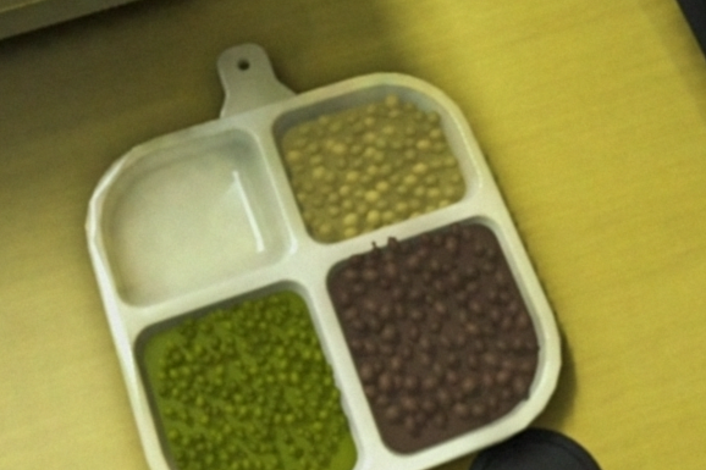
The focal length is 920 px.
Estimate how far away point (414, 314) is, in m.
0.371
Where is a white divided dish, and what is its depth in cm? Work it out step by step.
Position in the image: (176, 255)
Opposite edges: (113, 340), (500, 193)
Span in the image = sqrt((500 - 113)**2 + (340 - 193)**2) = 414 px
Physical span ~ 16.8 cm
Depth = focal length * physical span / span in the image = 920 * 16.8 / 414 = 37.3 cm
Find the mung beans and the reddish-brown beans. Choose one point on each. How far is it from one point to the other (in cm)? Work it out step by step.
Mung beans: pixel (260, 413), depth ~ 35.7 cm
Reddish-brown beans: pixel (425, 305), depth ~ 37.6 cm
Gap across the image ~ 7.6 cm
Depth gap = 37.6 - 35.7 = 1.9 cm
Total distance = sqrt(gap across the image**2 + depth gap**2) = sqrt(7.6**2 + 1.9**2) = 7.8 cm
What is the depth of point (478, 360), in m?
0.366
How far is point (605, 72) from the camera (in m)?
0.434
